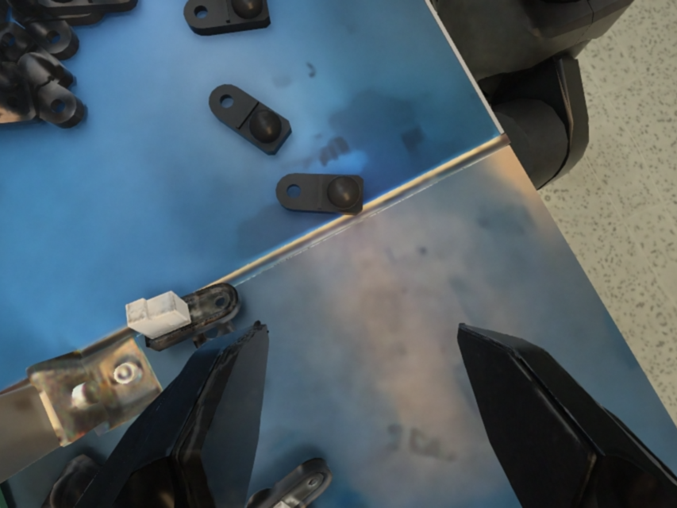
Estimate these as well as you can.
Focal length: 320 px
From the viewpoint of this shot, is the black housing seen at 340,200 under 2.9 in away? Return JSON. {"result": false}
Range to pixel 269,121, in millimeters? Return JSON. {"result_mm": 153}
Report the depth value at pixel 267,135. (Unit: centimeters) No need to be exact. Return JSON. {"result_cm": 15}
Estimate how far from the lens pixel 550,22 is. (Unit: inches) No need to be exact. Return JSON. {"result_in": 9}
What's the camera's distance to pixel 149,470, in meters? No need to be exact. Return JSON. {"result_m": 0.05}
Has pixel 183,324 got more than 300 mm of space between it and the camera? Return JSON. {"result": false}
